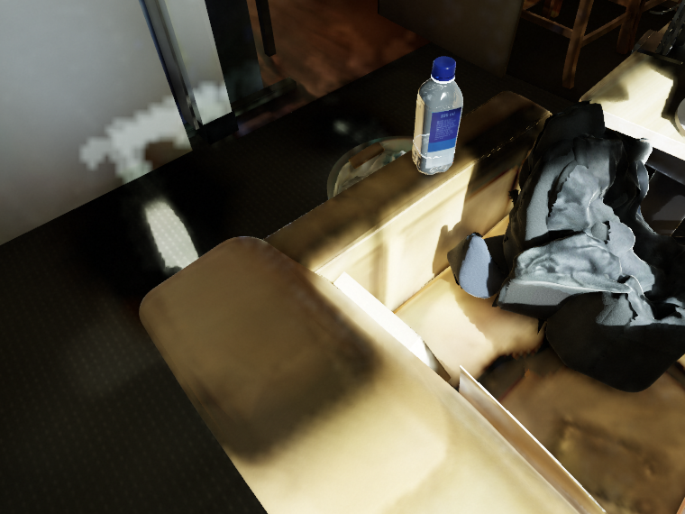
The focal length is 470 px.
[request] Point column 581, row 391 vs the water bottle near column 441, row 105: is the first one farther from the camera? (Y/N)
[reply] Y
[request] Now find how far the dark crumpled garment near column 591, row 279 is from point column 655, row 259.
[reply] about 133 millimeters
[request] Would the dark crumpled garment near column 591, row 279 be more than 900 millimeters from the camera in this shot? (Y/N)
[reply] N
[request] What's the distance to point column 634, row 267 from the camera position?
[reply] about 659 millimeters
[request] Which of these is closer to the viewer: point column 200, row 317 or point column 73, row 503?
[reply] point column 200, row 317
